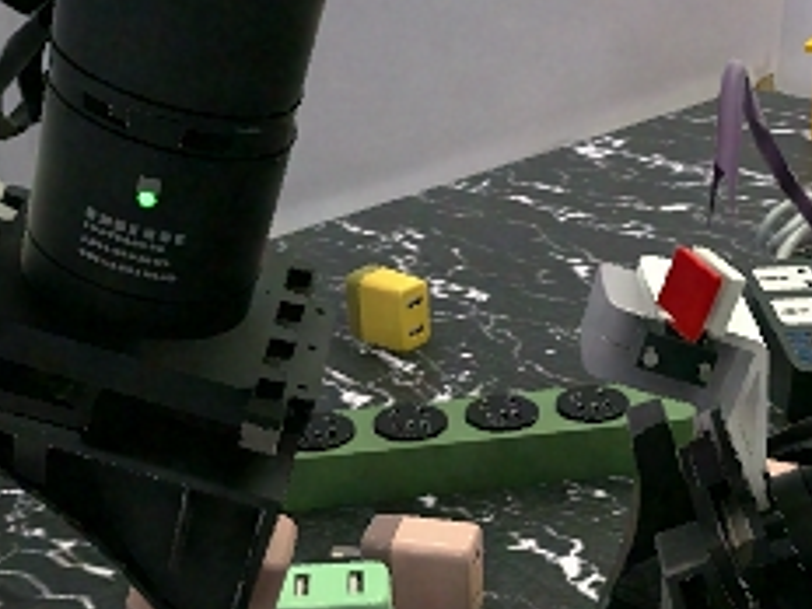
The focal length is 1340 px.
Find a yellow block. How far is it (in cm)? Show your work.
Location: (376, 302)
Endpoints: (346, 309), (427, 309)
Apparent size = 427 − 346 = 81 px
True size ≈ 4.9 cm
Distance = focal length × true size ÷ apparent size = 1340 × 4.9 ÷ 81 = 81.1 cm
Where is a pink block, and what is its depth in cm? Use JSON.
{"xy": [421, 561], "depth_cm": 52.5}
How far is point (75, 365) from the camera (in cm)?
30.7
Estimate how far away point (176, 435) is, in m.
0.331
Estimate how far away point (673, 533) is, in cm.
38.2
